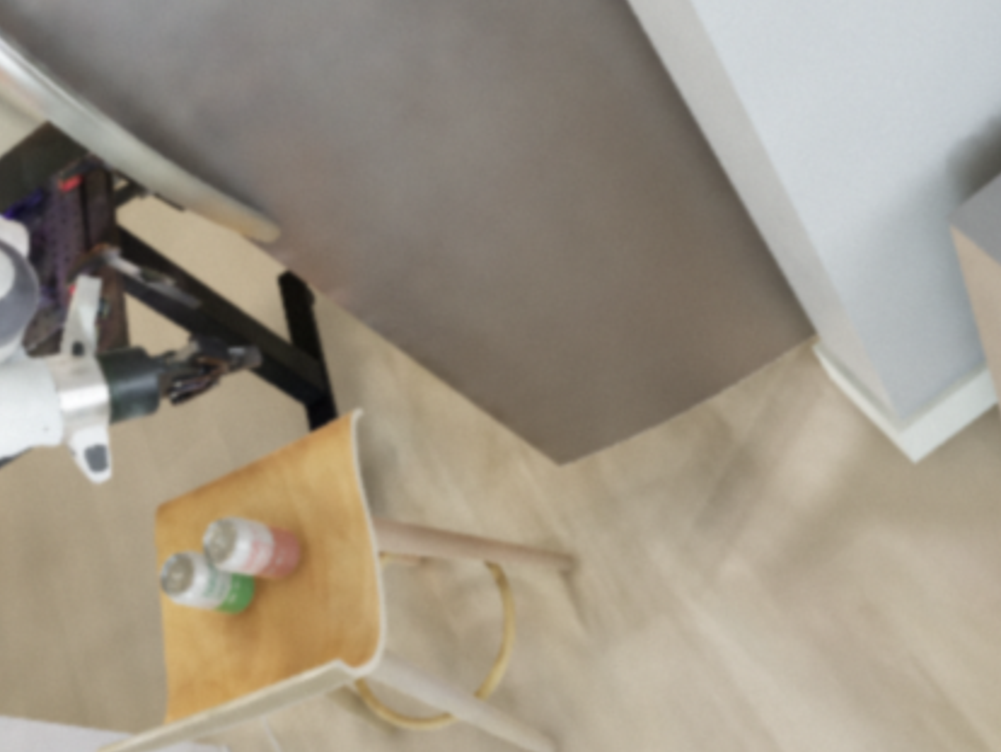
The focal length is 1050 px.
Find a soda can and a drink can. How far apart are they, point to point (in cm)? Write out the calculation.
Soda can: pixel (192, 571), depth ≈ 127.9 cm
Drink can: pixel (223, 547), depth ≈ 126.3 cm
Offset in the image plane ≈ 5.2 cm
Depth offset = 127.9 - 126.3 = 1.6 cm
Total distance = sqrt(offset in the image plane^2 + depth offset^2) = sqrt(5.2^2 + 1.6^2) = 5.4 cm
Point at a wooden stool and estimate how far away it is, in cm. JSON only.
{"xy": [247, 658], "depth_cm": 133.4}
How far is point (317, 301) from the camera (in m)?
2.341
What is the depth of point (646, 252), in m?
1.314
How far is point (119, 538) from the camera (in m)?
2.404
